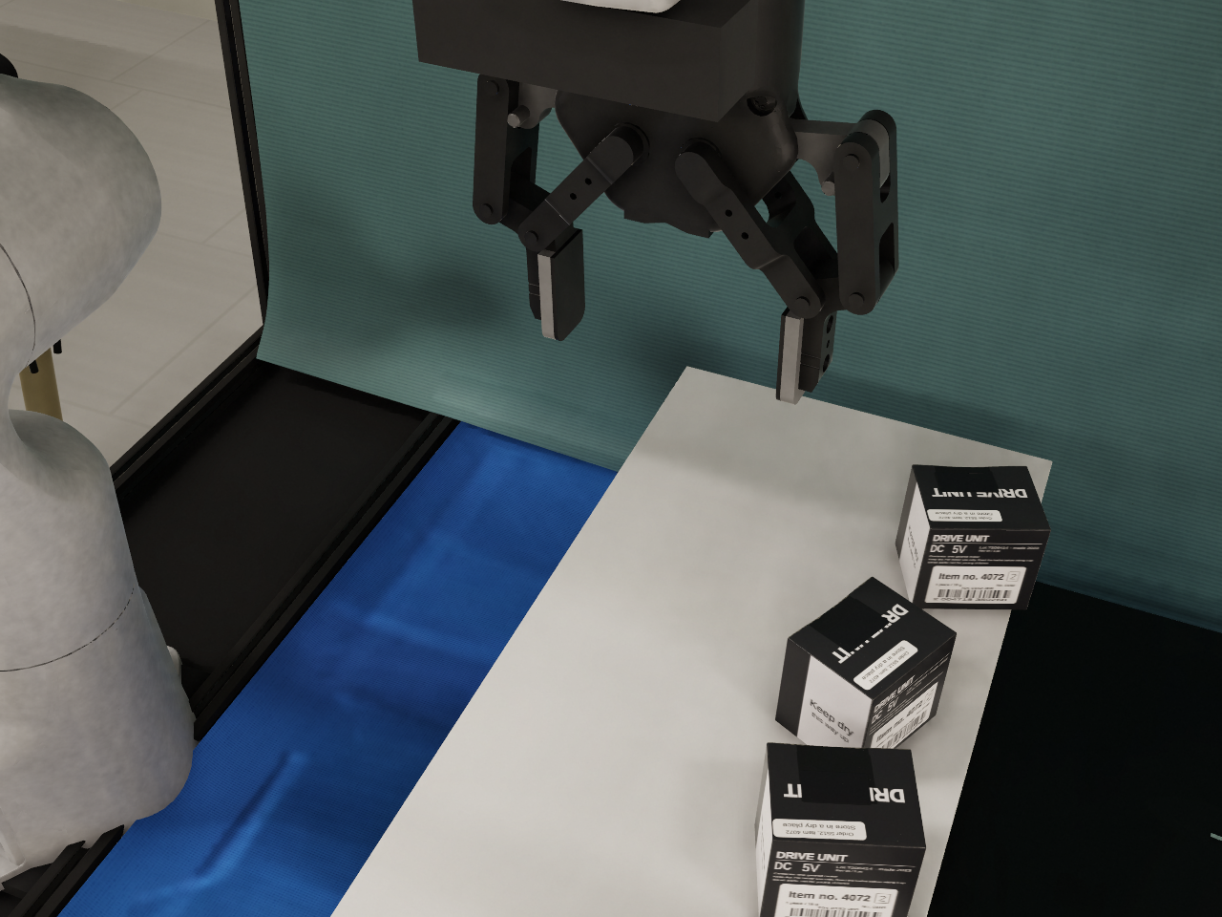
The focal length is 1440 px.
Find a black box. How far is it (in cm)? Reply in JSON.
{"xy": [974, 539], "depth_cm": 67.6}
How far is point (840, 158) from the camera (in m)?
0.43
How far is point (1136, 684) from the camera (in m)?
0.81
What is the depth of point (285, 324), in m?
1.12
